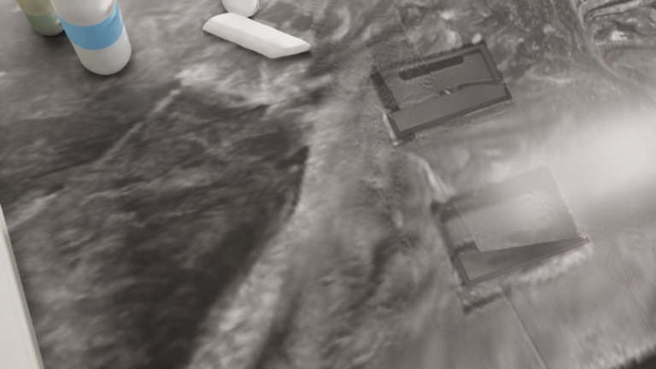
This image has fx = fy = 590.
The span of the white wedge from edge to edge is 4.6 cm.
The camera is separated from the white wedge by 96.0 cm.
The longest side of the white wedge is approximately 15.1 cm.
